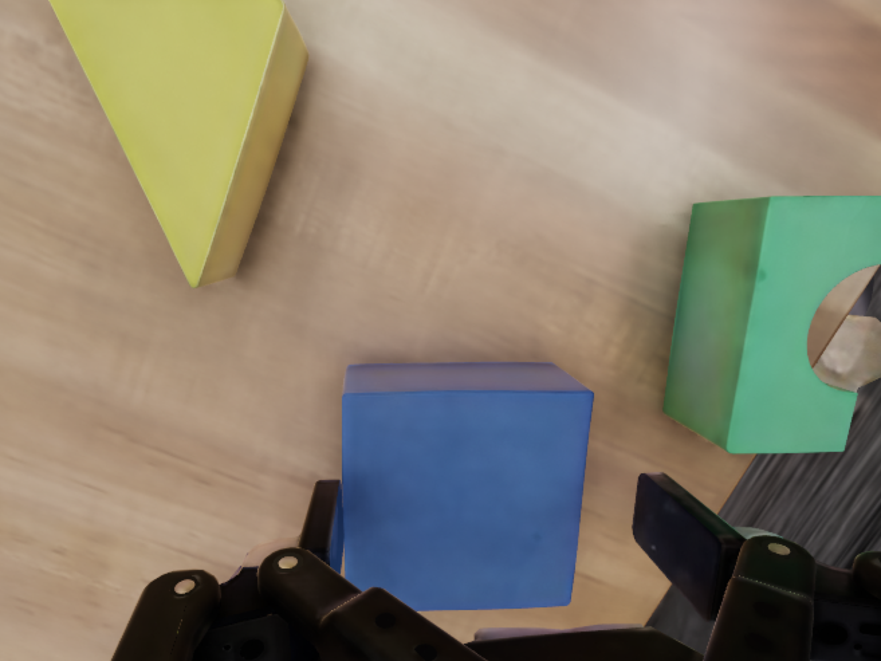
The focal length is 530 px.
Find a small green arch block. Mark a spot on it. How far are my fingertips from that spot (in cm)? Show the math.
Where the fingertips would meet: at (480, 484), depth ≈ 16.6 cm
Small green arch block: at (740, 341), depth ≈ 15.5 cm
Ahead = object depth - fingertip depth = 15.5 - 16.6 = -1.1 cm
Right of the fingertips ≈ 7.5 cm
Down from the fingertips ≈ -4.4 cm
Distance = √(ahead² + right² + down²) = √((-1.1)² + 7.5² + (-4.4)²) = 8.8 cm
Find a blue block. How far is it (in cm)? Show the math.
Pixel: (449, 503)
Edge pixels: (467, 362), (467, 609)
Size in pixels = 609 - 362 = 247 px
True size ≈ 8.1 cm
Depth = focal length · true size / size in pixels = 530 · 8.1 / 247 = 17.4 cm
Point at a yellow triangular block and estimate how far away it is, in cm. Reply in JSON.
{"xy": [177, 93], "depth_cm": 12.9}
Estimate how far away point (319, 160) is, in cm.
17.0
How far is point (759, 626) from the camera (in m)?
0.081
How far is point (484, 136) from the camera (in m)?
0.170
